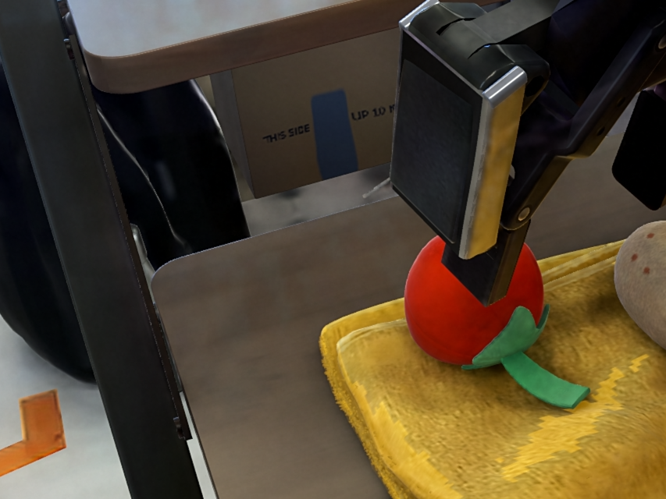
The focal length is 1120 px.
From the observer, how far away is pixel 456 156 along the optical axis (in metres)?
0.259

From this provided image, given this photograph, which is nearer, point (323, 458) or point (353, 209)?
point (323, 458)

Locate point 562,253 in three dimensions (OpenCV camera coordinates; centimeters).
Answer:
(10.2, 0.2, 49.5)

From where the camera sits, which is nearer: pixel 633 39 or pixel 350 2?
pixel 633 39

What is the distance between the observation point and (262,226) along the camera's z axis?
178.7 cm

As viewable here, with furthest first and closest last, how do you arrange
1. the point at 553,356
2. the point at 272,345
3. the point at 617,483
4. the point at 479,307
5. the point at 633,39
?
the point at 272,345 > the point at 553,356 > the point at 479,307 > the point at 617,483 > the point at 633,39

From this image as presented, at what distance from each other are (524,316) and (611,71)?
0.466 ft

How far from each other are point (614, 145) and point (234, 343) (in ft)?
0.731

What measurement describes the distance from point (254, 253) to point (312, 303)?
5.0 cm

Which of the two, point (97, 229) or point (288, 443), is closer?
point (288, 443)

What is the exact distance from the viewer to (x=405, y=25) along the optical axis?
252 millimetres

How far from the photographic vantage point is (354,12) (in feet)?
1.404

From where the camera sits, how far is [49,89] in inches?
19.52

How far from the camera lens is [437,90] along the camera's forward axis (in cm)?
25.2

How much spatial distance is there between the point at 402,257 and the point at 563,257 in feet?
0.241

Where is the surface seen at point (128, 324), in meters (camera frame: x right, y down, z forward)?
(-0.091, 0.034, 0.500)

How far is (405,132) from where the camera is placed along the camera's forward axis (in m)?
0.273

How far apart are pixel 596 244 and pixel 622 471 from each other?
0.543 ft

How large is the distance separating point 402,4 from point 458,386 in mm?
148

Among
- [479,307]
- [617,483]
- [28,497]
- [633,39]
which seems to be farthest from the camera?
[28,497]

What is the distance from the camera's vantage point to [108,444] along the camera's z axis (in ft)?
4.694

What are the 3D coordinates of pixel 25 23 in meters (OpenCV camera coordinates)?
(-0.135, -0.100, 0.494)

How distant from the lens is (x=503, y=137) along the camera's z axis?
0.251m
